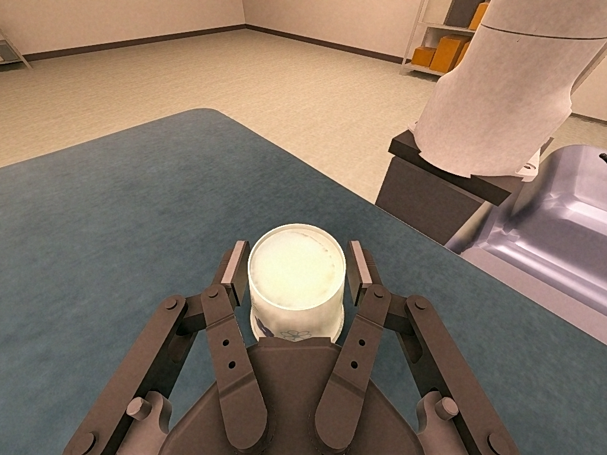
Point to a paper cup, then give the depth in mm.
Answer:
(280,297), 109 mm

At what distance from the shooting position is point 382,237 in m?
0.242

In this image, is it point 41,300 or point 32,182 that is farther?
point 32,182

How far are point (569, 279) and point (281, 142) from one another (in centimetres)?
180.3

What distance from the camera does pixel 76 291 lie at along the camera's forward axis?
0.652 feet

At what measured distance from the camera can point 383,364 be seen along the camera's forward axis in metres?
0.165

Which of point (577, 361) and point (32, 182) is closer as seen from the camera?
point (577, 361)

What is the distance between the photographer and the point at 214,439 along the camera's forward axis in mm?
67

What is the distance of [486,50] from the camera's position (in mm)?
224

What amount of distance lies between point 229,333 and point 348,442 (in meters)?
0.053

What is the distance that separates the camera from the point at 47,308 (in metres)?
0.189

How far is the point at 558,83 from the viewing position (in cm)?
21.2

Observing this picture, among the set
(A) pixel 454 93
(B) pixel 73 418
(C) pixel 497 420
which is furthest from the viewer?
(A) pixel 454 93

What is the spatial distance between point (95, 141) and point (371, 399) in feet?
1.712

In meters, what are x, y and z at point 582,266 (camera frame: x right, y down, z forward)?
(0.347, 0.049, 0.265)

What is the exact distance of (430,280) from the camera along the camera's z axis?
0.687 feet

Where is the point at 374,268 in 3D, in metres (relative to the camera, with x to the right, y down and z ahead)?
(0.043, 0.025, 0.128)

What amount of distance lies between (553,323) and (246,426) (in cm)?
26.5
